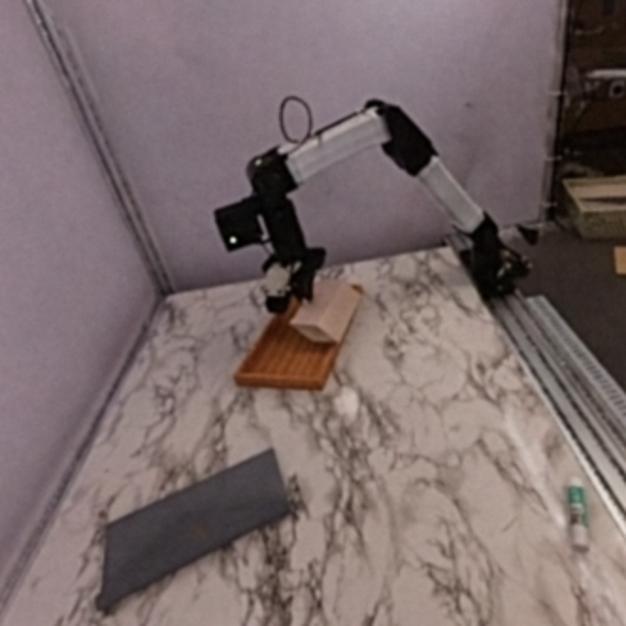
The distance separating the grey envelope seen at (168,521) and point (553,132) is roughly 1.082 m.
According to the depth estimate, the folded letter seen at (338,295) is 0.859 m from the camera.
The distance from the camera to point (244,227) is 0.725 m.
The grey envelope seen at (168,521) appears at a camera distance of 0.652 m.
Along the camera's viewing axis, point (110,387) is 0.934 m out.
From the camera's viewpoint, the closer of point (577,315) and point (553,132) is point (577,315).
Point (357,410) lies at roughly 0.717 m from the camera.
